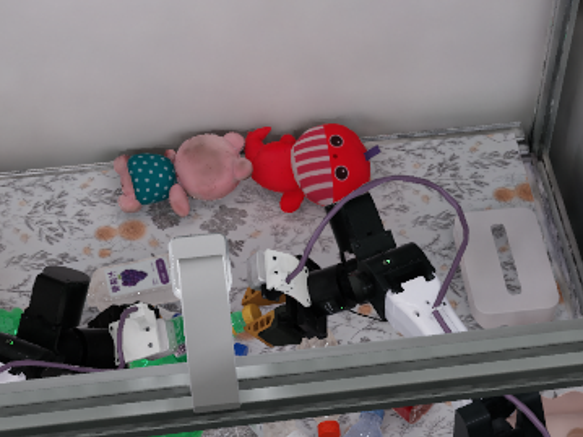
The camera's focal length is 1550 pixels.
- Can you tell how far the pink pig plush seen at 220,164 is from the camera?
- The camera depth at the pink pig plush seen at 220,164 is 2.33 m.
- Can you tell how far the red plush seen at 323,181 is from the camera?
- Measured from the camera, the red plush seen at 323,181 is 2.32 m away.
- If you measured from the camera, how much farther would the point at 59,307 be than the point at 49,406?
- The difference in camera distance, the point at 59,307 minus the point at 49,406, is 0.74 m.
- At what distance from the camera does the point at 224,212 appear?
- The depth of the point at 224,212 is 2.37 m.
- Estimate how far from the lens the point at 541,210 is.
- From where the picture was taken, the point at 541,210 is about 2.40 m away.
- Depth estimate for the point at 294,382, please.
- Looking through the camera, the point at 294,382 is about 1.06 m away.
